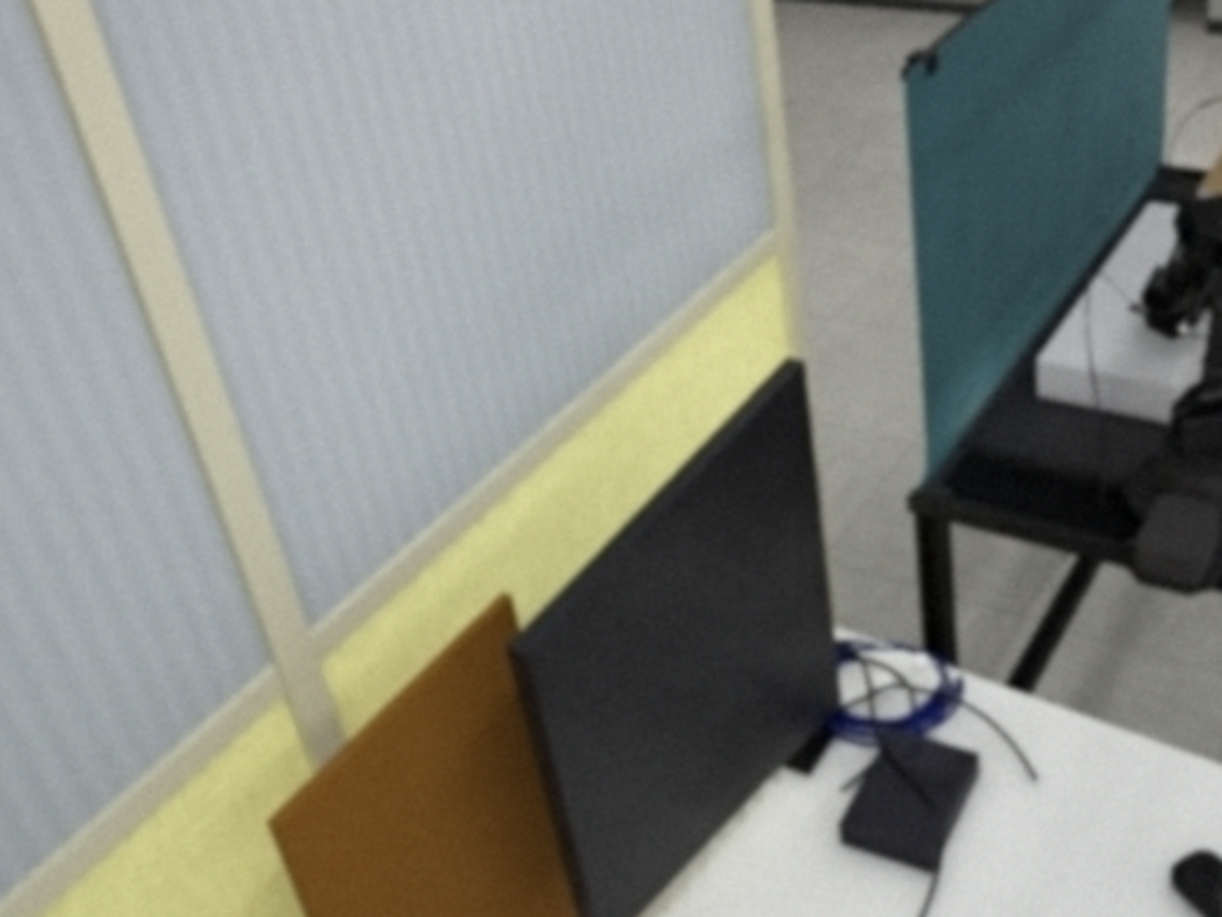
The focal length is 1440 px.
Would a 0.3 ft slot accommodate the small black box near 885,824 widthwise? Reply YES or NO. NO
What is the true 3D distance from the desk mouse near 1213,873 to the small black box near 885,824 in feet? Digits only. 1.1
